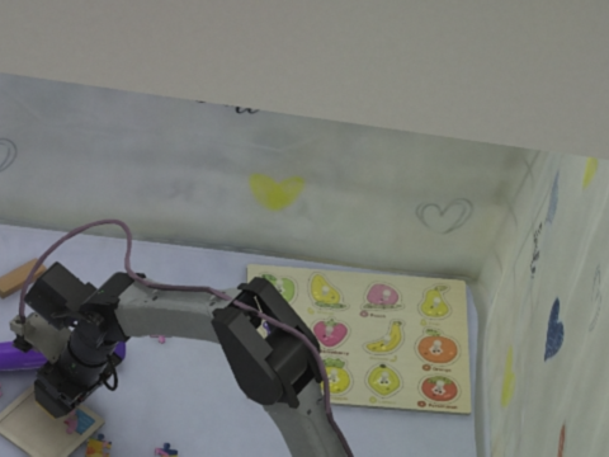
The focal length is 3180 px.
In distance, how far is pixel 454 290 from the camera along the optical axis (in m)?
4.377

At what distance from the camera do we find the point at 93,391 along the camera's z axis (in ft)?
13.356

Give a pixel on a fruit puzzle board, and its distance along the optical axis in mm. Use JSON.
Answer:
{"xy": [357, 320], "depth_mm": 4318}

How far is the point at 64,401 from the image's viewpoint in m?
4.070

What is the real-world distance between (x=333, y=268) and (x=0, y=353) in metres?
0.502

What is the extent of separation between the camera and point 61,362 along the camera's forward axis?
4.047 metres

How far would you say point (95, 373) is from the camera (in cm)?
403.6

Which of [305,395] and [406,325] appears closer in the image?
[305,395]

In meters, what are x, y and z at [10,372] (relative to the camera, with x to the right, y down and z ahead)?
(-0.386, 0.189, 4.187)

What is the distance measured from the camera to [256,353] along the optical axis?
148.15 inches

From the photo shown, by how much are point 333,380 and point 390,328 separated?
126 mm

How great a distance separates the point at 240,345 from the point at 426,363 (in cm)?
57.8

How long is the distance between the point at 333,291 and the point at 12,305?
0.439 meters

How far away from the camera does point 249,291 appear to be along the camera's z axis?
149.51 inches

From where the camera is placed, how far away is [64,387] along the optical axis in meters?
4.047

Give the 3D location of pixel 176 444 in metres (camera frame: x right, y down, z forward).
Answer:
(-0.166, 0.282, 4.146)

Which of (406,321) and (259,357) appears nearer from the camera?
(259,357)

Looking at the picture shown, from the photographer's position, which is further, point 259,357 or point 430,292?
point 430,292
